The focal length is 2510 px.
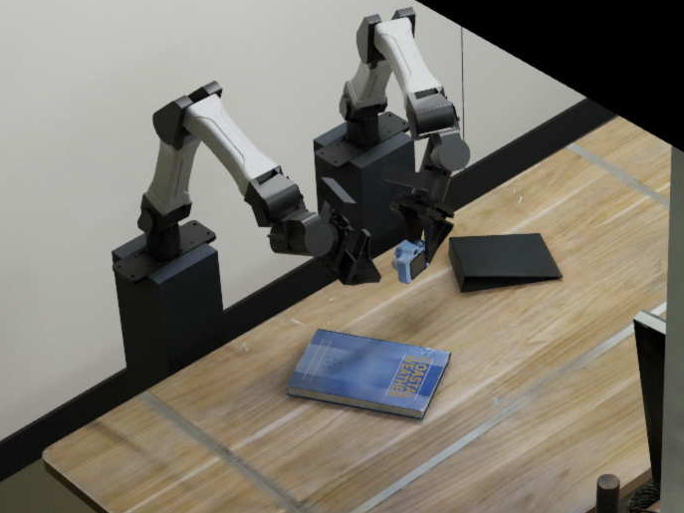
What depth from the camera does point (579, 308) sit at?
445.9 cm

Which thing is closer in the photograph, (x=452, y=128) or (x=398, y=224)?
(x=452, y=128)

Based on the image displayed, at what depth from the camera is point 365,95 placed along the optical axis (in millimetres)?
4731

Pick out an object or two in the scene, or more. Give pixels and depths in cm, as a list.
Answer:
- blue book [387,364]: 432.8 cm

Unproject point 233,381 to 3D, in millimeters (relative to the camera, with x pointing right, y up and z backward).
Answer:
(-188, -215, -4347)

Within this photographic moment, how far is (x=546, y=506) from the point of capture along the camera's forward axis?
4.063m

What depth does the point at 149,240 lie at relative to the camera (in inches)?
181.48

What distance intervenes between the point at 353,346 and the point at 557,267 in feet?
1.400

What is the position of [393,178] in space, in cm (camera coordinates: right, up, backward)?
(8.9, 13.3, -431.2)

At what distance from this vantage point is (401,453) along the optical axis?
4.179m

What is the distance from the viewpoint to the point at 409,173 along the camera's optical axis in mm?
4299

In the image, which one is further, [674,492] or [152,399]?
[152,399]

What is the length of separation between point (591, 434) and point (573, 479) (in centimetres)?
11.4

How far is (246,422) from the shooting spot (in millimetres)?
4258

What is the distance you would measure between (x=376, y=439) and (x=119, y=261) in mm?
696

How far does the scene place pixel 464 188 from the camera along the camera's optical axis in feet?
20.149

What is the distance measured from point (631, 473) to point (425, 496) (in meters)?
0.340

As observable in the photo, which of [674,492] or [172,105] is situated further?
[172,105]
